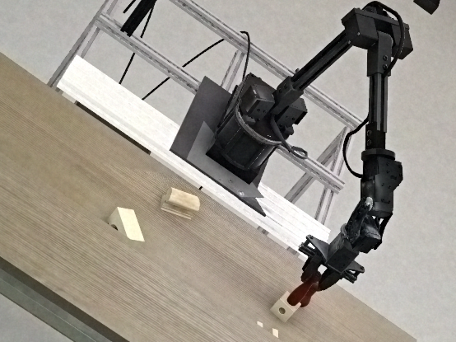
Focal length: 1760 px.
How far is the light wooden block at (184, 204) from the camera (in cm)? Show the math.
Actual span ≈ 5.9 cm
Endpoints: (162, 197), (199, 210)
Span in the image = sqrt((199 - 162)^2 + (210 - 197)^2) = 39 px
Distance from the camera = focal length * actual span / span in the image = 1760 * 5.9 / 39 = 266.3 cm
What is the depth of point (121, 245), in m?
2.32
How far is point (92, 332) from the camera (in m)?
2.39
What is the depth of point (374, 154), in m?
2.51
